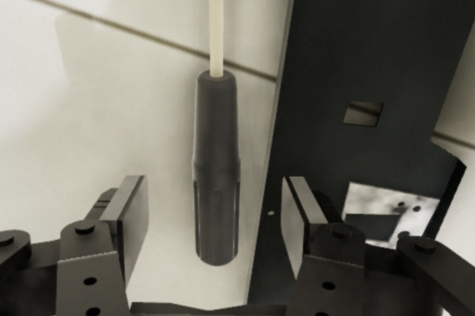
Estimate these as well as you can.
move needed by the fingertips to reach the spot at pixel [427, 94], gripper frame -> right: 8 centimeters; up: 4 centimeters; forward: 1 centimeter
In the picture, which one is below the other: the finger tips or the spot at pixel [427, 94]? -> the finger tips
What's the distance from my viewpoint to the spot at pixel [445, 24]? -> 14 centimeters
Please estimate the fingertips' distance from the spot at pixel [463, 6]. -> 11 centimeters
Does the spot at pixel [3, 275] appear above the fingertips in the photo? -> no
